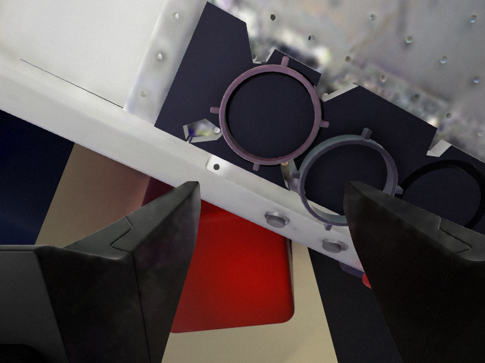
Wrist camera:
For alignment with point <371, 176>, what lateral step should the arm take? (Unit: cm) right by 5.2 cm
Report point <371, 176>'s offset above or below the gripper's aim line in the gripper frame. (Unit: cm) down by 1.4 cm
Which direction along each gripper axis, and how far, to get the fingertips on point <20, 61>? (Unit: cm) left by 14.6 cm, up by 3.5 cm, forward by 10.2 cm
